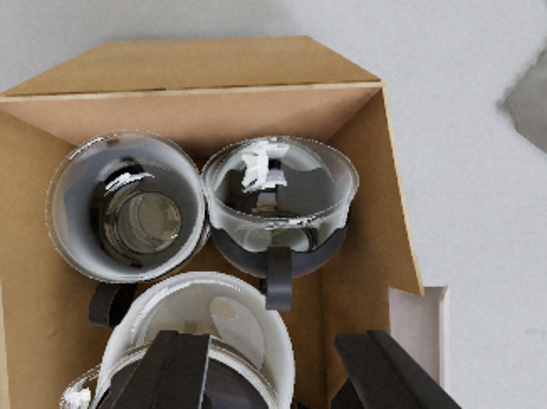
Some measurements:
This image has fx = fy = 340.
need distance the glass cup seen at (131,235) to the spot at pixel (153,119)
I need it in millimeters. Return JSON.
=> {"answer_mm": 76}
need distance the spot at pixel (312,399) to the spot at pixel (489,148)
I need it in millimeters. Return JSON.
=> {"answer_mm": 229}
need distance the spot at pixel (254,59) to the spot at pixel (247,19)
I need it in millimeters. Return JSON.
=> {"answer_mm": 109}
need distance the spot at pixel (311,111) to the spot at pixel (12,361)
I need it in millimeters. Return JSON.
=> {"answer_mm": 162}
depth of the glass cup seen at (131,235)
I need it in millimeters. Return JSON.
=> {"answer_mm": 194}
